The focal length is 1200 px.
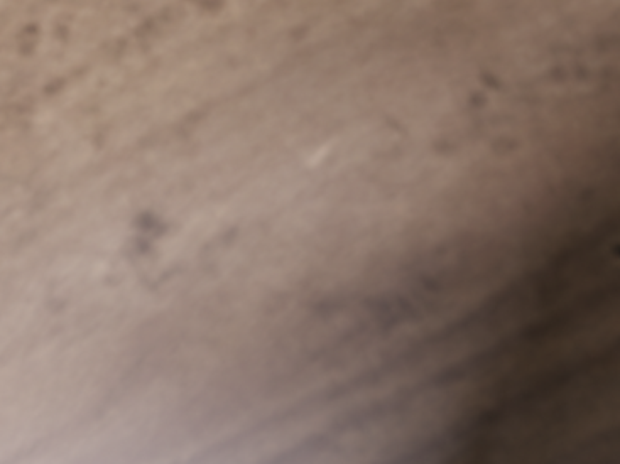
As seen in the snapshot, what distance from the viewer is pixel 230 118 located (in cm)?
18.3

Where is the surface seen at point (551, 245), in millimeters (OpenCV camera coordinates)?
(35, 2, 176)

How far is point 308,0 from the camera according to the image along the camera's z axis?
7.27 inches

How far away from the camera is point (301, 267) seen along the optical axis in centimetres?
17.9

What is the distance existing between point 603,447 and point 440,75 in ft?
0.195

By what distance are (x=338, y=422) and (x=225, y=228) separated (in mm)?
34

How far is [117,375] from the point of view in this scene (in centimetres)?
18.0

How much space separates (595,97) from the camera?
178 millimetres

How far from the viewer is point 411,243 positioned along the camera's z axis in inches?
7.00

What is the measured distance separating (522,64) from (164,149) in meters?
0.055

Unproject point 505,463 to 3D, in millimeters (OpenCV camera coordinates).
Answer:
(28, 33, 172)

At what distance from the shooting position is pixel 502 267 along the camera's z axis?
176 millimetres

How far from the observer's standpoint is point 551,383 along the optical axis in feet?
0.568

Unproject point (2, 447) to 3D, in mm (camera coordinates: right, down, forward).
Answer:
(-47, 33, 180)

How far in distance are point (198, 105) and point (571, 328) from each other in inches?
2.56

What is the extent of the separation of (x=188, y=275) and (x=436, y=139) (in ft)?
0.140

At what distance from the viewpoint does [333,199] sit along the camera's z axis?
0.180 m

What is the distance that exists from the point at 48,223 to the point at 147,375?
2.8cm
